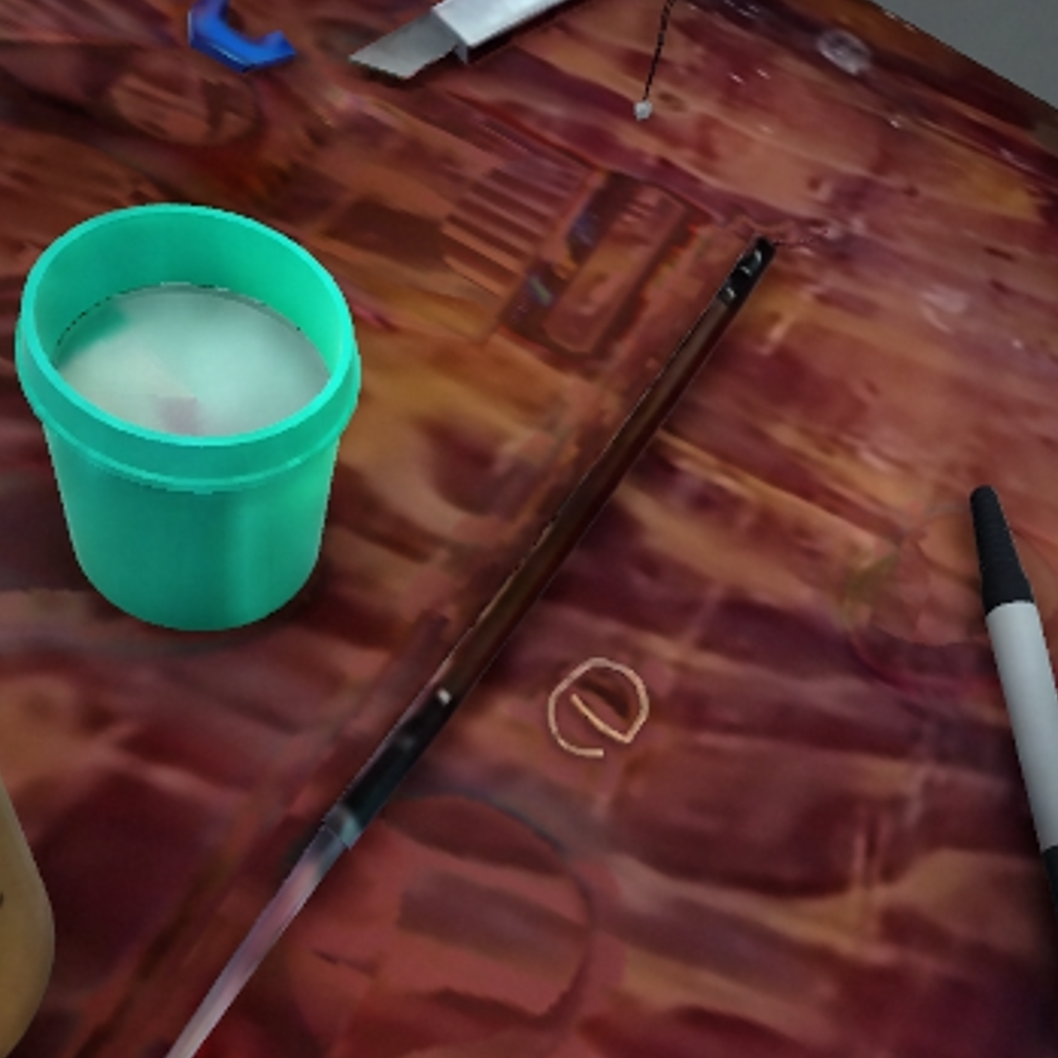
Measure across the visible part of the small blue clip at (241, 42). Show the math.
True span: about 3.0 cm
Endpoints: (191, 9), (277, 66)
Span in pixels = sqrt((277 - 191)^2 + (66 - 9)^2) = 103 px
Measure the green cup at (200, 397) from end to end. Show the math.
True span: about 8.7 cm
Endpoints: (139, 206), (269, 612)
Span in pixels = sqrt((269 - 139)^2 + (612 - 206)^2) = 426 px
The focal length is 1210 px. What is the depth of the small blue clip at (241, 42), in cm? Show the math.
Distance = focal length * true span / span in pixels = 1210 * 3.0 / 103 = 35.2 cm
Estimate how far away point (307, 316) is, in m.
0.256
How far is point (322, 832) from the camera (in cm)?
26.1
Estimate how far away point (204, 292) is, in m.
0.260
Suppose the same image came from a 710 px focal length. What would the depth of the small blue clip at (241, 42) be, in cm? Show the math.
Distance = focal length * true span / span in pixels = 710 * 3.0 / 103 = 20.7 cm
